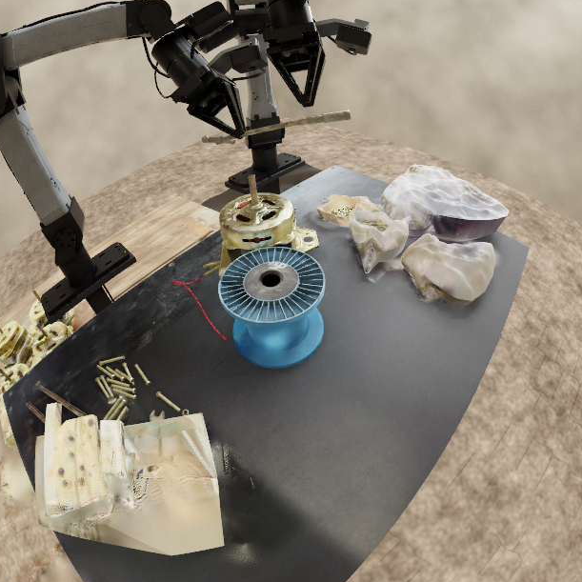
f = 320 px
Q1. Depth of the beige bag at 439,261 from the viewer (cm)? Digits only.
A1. 44.5

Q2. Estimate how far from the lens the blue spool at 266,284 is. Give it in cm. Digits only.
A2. 38.2

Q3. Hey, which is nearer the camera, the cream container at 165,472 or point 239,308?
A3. cream container at 165,472

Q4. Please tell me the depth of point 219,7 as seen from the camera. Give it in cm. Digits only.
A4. 32.9

